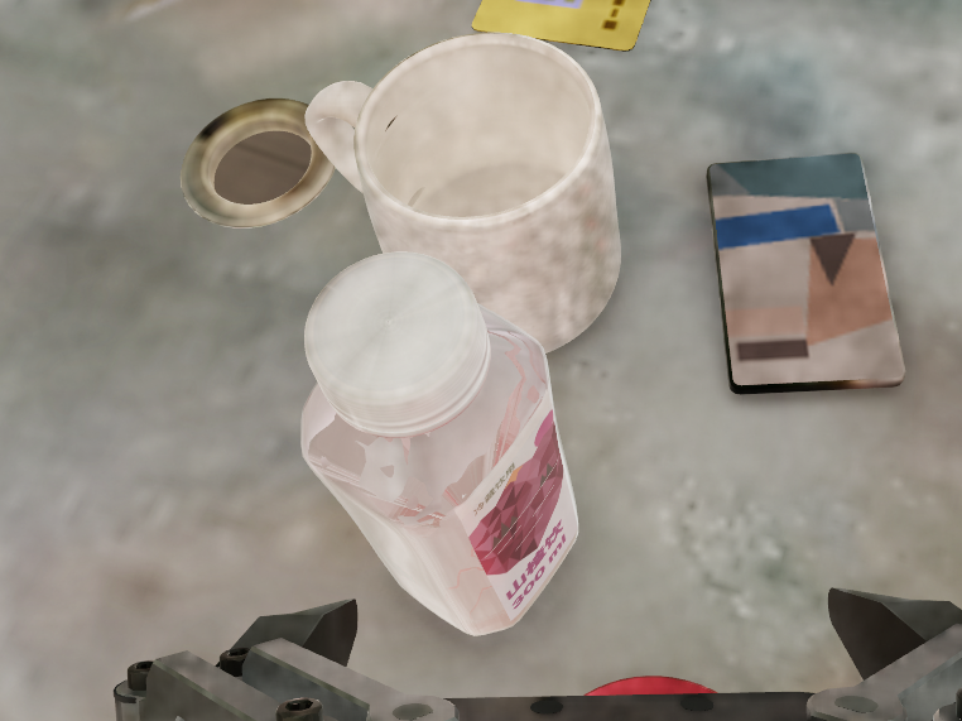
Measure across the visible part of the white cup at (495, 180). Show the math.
Actual size: about 12.0 cm
Opposite edges: (417, 52), (585, 328)
Size in the image = sqrt((585 - 417)^2 + (328 - 52)^2) = 323 px
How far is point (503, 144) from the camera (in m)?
0.423
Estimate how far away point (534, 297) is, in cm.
36.6
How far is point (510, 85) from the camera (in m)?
0.390
